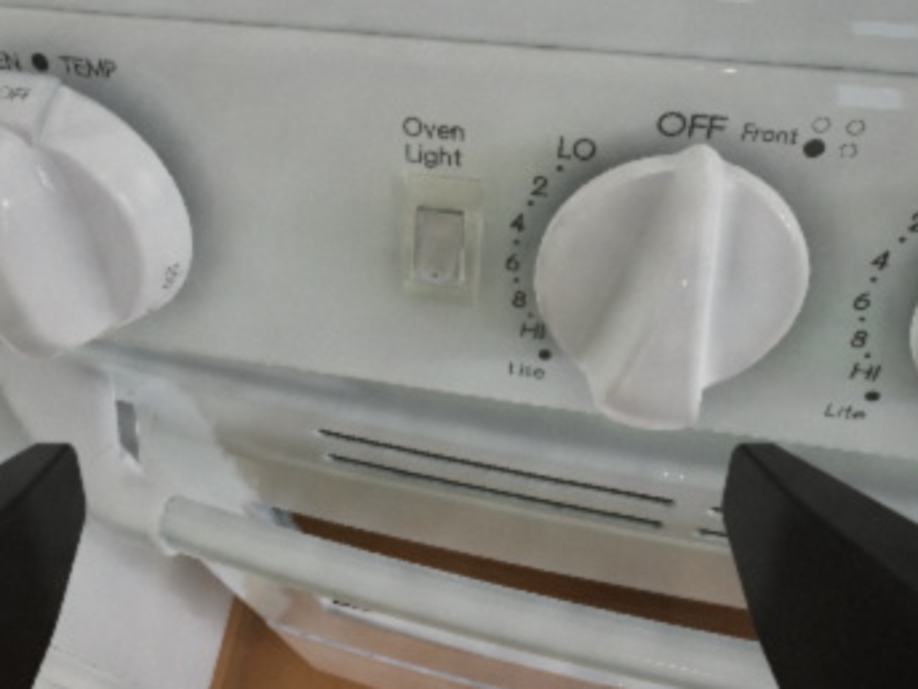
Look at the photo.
### Verify: width of the stove knob near (615, 268) > 2.7cm? Reply YES or NO.
YES

### Tell me how far into the scene the oven knob near (108, 257) sits, measured from the camera. Roughly is fine.
~19cm

### In three-dimensional space, how far apart are the stove knob near (615, 268) and the small light switch near (449, 225)? Roughly is fine.
~4cm

